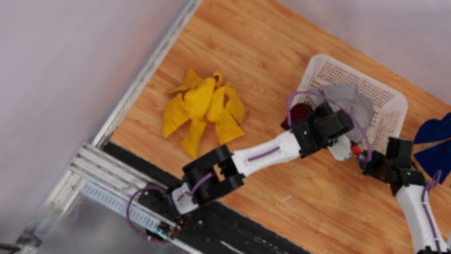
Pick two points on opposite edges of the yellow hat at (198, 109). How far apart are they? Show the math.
True span ≈ 24.4 cm
Opposite edges: (162, 127), (236, 92)
Apparent span = √((236 − 162)² + (127 − 92)²) = 82 px
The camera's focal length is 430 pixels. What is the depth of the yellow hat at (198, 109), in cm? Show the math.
Depth = focal length × true span ÷ apparent span = 430 × 24.4 ÷ 82 = 128.0 cm
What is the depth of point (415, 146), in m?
1.459
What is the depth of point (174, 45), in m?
1.370
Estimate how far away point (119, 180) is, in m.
1.233
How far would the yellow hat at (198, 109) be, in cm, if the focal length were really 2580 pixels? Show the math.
Depth = focal length × true span ÷ apparent span = 2580 × 24.4 ÷ 82 = 767.7 cm
